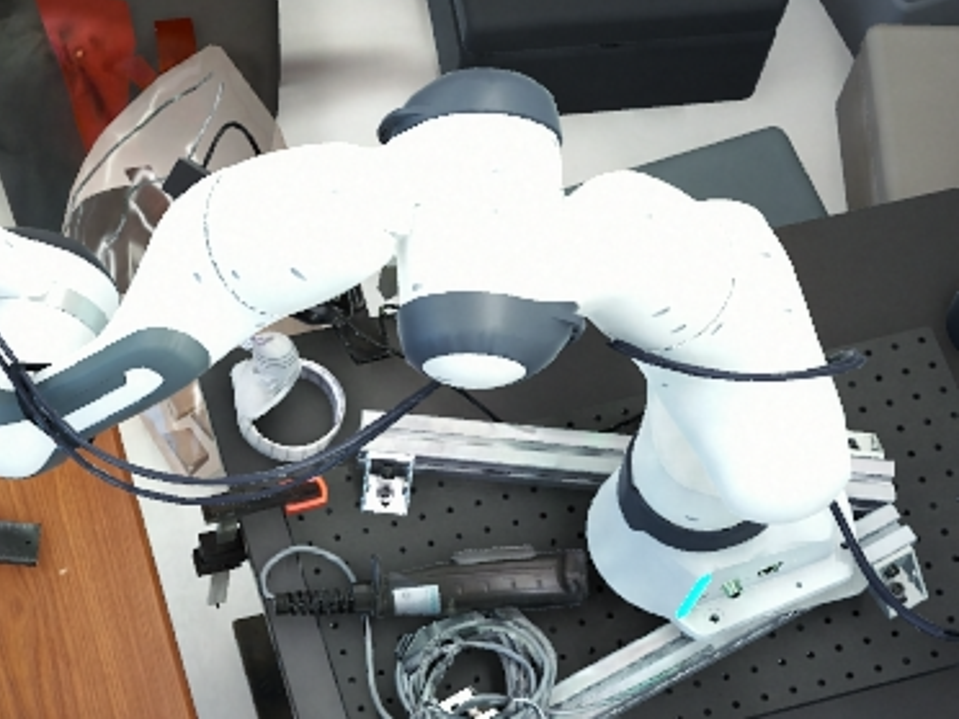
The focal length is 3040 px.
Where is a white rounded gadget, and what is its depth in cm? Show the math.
Location: (274, 377)
Edge pixels: (237, 365), (329, 440)
Apparent size = √((329 - 237)² + (440 - 365)²) = 119 px
Physical size ≈ 10.4 cm
Distance = focal length × physical size / apparent size = 3040 × 10.4 / 119 = 265.7 cm
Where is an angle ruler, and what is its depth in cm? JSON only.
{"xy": [9, 545], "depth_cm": 258.3}
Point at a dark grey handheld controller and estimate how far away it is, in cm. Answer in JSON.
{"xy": [511, 581], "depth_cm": 254.9}
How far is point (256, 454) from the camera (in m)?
2.657
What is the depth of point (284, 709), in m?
3.257
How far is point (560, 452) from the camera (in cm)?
261.8
